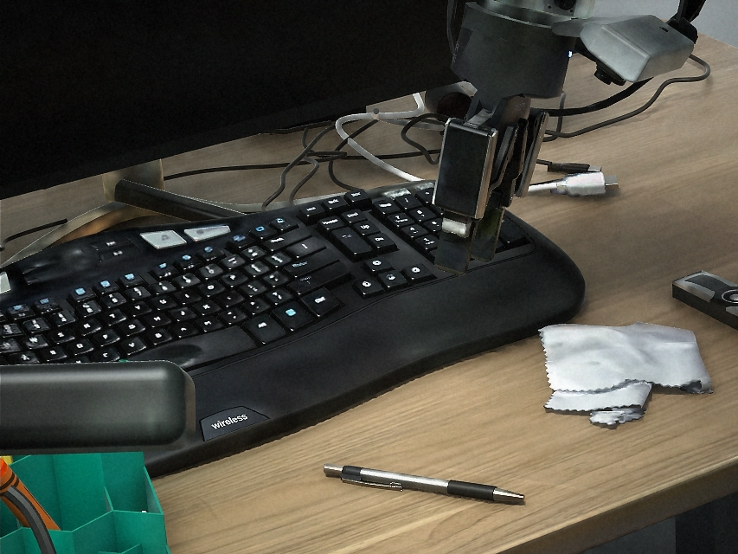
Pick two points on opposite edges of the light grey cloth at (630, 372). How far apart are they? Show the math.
Real span ≈ 10.6 cm
Edges: (546, 375), (706, 370)
Apparent span = √((706 − 546)² + (375 − 370)²) = 160 px
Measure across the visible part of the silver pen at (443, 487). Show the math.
Real span ≈ 13.2 cm
Edges: (323, 471), (524, 499)
Apparent span = √((524 − 323)² + (499 − 471)²) = 203 px
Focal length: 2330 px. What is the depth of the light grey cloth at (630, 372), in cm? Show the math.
Depth = focal length × real span / apparent span = 2330 × 10.6 / 160 = 154.4 cm
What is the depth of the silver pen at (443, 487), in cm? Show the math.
Depth = focal length × real span / apparent span = 2330 × 13.2 / 203 = 151.5 cm
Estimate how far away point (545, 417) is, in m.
1.514
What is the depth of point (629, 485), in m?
1.429
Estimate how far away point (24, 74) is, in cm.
164.1
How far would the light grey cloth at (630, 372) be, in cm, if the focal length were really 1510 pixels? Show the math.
Depth = focal length × real span / apparent span = 1510 × 10.6 / 160 = 100.0 cm
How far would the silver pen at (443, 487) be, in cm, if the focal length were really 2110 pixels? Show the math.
Depth = focal length × real span / apparent span = 2110 × 13.2 / 203 = 137.2 cm
